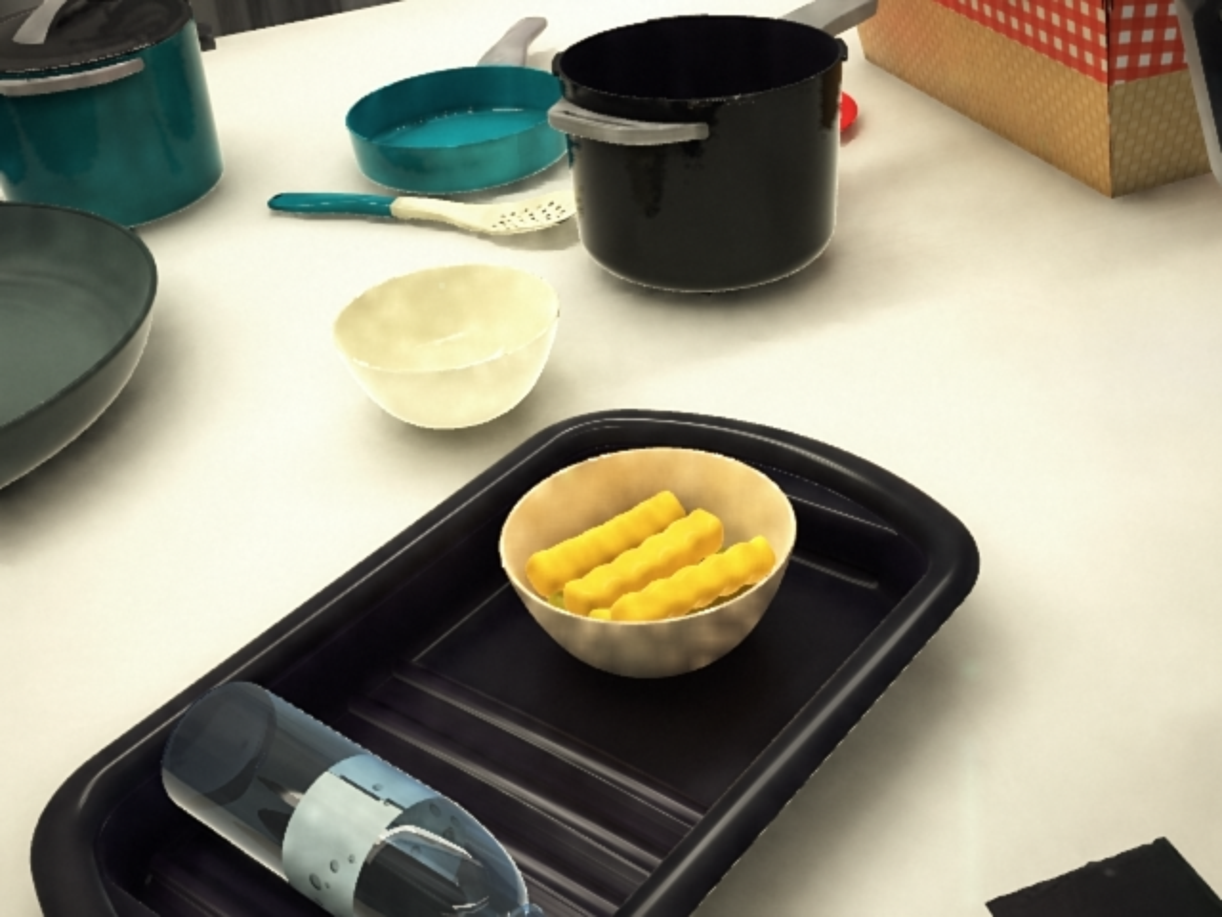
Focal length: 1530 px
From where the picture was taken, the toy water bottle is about 33.8 cm away.
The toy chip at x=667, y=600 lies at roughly 39.9 cm from the camera.
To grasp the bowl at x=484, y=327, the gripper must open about 7.9 cm.
